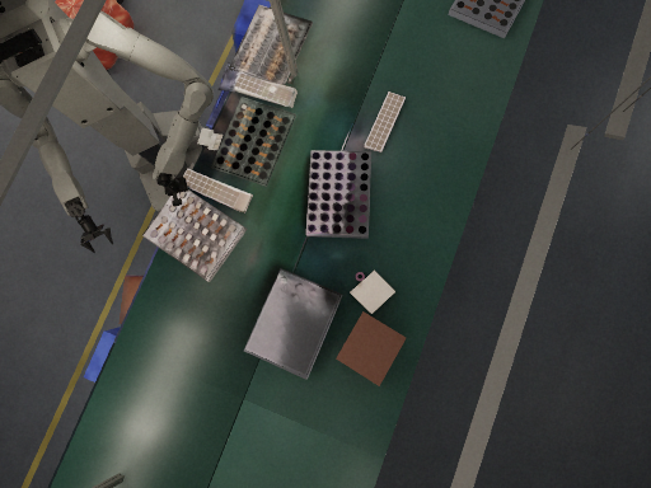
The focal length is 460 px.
**If I'm looking through this camera, how far away is the dark grey tray at 258,156?**
2.44 metres

**Which of the spot at pixel 497,389 and the spot at pixel 359,329 is at the front, depth-wise?**
the spot at pixel 497,389

**Give me the range from the camera to the spot at pixel 192,200.**
2.39 metres

**Can you measure the spot at pixel 192,200 to the dark grey tray at 258,156?**
0.41 metres

**How far from the camera would you say the spot at pixel 174,224 is?**
2.37 metres

